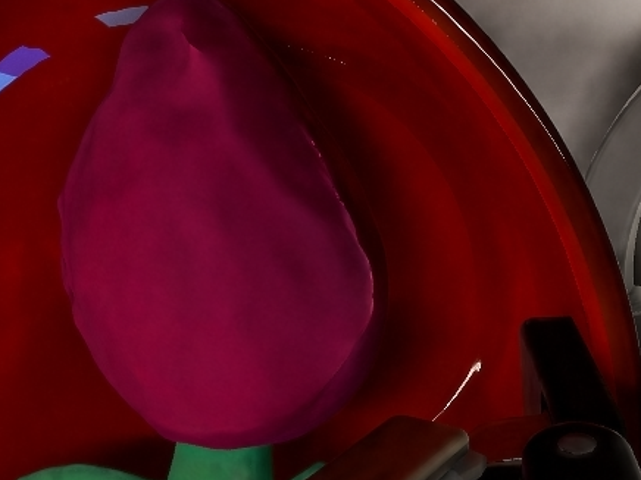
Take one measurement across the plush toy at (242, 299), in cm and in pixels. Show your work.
Real span ≈ 5.6 cm
Opposite edges: (58, 263), (385, 327)
Apparent span = √((385 − 58)² + (327 − 263)²) = 333 px
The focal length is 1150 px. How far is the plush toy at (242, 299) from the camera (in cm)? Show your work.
Depth = focal length × real span ÷ apparent span = 1150 × 5.6 ÷ 333 = 19.3 cm
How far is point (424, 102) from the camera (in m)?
0.198
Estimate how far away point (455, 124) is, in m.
0.194
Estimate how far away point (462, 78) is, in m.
0.178
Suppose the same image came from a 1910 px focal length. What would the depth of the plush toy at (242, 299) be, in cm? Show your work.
Depth = focal length × real span ÷ apparent span = 1910 × 5.6 ÷ 333 = 32.1 cm
